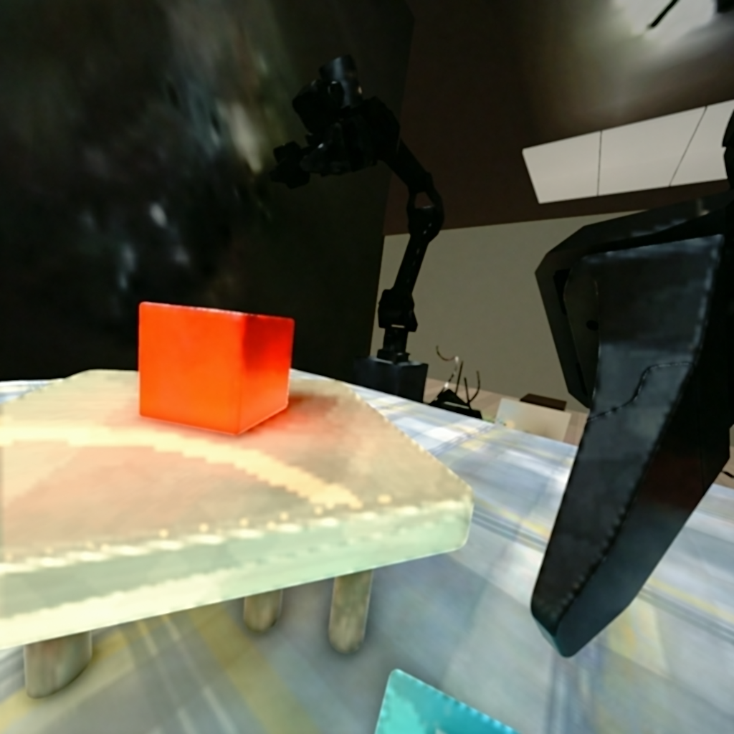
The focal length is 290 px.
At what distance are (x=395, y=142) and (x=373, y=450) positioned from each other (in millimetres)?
666

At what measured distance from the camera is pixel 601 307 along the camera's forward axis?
0.069 m

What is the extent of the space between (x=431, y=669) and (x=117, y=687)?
68mm

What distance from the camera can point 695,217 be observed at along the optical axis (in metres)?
0.062

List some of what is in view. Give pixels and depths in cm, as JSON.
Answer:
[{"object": "red block", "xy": [194, 385], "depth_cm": 7.4}, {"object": "cream square slab", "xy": [88, 525], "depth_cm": 4.0}]

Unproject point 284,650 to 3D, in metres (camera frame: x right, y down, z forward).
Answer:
(-0.020, 0.069, 0.071)

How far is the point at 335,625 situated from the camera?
2.83 inches

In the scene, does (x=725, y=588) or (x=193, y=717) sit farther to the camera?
(x=725, y=588)

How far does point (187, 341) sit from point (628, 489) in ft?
0.305

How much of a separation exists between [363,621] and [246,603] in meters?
0.030

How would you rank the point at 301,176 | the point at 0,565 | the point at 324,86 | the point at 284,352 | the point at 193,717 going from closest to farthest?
1. the point at 0,565
2. the point at 193,717
3. the point at 284,352
4. the point at 324,86
5. the point at 301,176

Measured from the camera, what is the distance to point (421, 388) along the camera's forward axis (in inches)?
30.08

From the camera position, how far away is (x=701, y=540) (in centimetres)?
13.6

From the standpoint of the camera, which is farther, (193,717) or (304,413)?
(304,413)

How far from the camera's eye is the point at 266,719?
58 mm

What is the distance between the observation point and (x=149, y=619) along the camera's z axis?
73mm

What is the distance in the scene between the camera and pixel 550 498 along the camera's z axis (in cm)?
15.7

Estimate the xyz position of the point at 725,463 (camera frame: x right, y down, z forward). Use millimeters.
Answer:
(89, 24, 73)
